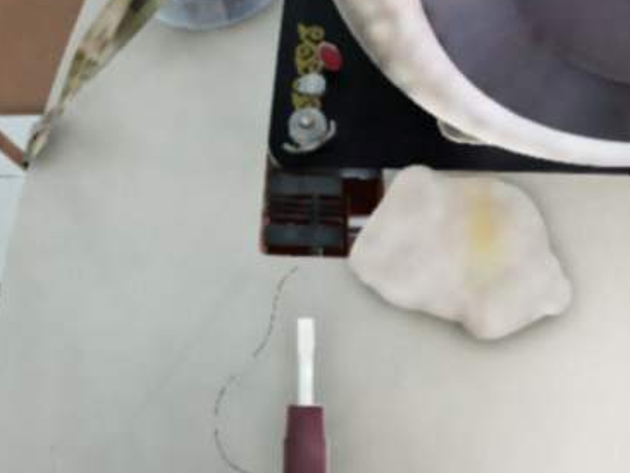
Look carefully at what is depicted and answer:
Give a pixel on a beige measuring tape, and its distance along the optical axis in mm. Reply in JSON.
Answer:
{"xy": [123, 9], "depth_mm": 123}

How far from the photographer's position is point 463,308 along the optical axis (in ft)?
0.535

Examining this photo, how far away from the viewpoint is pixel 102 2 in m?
0.220

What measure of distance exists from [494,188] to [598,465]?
4.19 inches

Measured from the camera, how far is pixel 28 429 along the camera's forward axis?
16.0 centimetres

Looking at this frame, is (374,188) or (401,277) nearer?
(401,277)

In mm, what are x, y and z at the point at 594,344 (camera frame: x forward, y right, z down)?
(163, 98, 41)

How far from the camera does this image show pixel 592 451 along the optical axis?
0.496 ft

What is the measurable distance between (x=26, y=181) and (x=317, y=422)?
153mm

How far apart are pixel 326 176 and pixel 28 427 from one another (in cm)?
14.7

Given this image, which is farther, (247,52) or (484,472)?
(247,52)

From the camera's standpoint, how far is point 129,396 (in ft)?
0.538

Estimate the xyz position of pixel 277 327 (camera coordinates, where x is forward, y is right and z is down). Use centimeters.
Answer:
(17.0, -1.2, 3.0)

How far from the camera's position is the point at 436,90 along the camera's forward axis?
0.074m

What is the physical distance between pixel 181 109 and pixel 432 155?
10.0cm

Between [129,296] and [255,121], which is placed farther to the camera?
[255,121]

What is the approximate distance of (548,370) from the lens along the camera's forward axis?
0.161 m

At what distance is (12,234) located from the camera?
183 millimetres
